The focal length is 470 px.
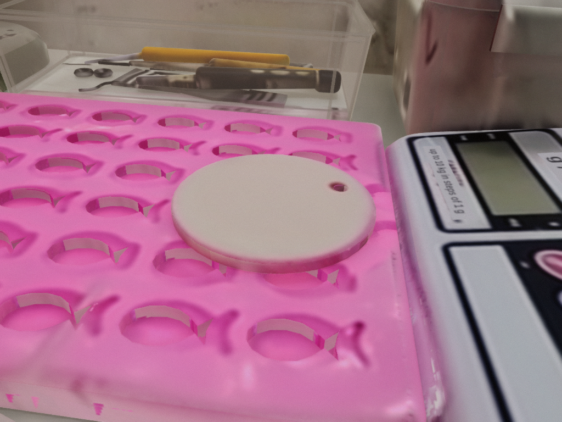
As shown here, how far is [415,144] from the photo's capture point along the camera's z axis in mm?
190

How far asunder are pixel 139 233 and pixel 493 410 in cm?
10.0

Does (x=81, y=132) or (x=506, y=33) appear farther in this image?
(x=81, y=132)

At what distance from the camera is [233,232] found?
0.134m

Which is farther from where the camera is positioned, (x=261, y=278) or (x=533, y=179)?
(x=533, y=179)

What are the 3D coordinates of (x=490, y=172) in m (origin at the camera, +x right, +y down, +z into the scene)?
(0.073, -0.013, 0.164)

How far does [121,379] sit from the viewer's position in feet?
0.316

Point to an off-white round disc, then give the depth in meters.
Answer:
(219,211), 0.143 meters

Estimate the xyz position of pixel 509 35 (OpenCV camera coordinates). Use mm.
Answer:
(84, -64, 173)

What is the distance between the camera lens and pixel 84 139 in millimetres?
197

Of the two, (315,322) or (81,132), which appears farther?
(81,132)

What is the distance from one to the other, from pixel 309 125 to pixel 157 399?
146 mm

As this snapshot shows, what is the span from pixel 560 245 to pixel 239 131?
0.134 metres

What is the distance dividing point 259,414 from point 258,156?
0.103m

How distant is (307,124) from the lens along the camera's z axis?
21.2cm

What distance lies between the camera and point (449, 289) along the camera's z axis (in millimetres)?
118

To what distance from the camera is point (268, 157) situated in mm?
174

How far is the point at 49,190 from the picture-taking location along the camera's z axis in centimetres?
15.6
